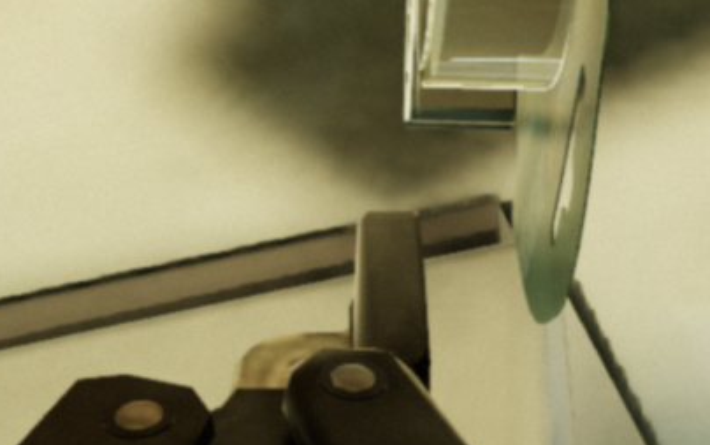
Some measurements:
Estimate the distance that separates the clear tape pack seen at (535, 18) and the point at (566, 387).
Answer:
about 0.135 m
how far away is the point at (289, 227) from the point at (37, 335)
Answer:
about 0.078 m
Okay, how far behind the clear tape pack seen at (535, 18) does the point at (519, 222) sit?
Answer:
about 0.046 m
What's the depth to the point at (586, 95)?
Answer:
about 0.185 m
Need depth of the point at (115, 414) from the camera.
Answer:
about 0.114 m
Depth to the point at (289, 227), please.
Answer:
about 0.367 m
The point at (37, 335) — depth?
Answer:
about 0.381 m
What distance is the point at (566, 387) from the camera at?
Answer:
about 0.323 m
